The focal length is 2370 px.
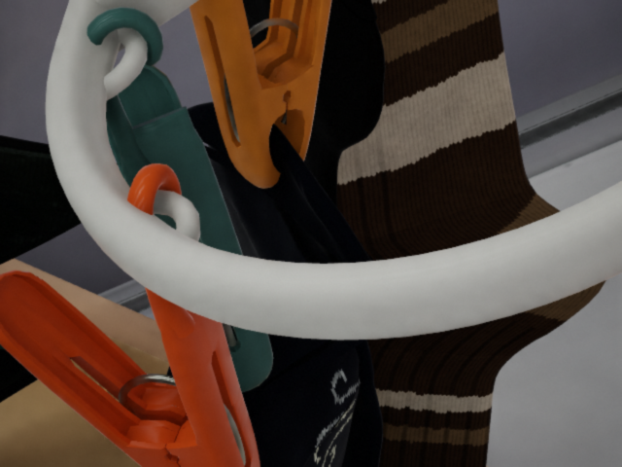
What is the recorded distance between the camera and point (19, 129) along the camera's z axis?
94.1cm

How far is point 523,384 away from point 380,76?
1.401 feet

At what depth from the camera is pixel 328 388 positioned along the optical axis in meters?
0.445

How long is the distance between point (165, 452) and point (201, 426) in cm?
1.3

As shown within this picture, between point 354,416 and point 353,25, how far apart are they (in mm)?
83

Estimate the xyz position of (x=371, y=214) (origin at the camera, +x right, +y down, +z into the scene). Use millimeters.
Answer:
(16, -5, 621)

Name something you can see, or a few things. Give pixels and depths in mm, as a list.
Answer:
- white clip hanger (178, 260): 326 mm

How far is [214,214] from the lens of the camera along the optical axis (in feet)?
1.299

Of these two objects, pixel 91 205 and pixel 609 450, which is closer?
pixel 91 205

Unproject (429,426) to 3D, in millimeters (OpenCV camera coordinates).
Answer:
(34, 55, 678)

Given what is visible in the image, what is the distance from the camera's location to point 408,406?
2.206 feet

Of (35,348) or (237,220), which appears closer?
(35,348)

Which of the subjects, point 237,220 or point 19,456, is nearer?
point 237,220

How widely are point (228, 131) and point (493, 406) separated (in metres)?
0.470

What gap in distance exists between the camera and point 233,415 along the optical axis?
1.260 ft

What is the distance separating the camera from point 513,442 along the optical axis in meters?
0.891

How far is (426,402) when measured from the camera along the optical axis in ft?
2.202

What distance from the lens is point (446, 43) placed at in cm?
59.7
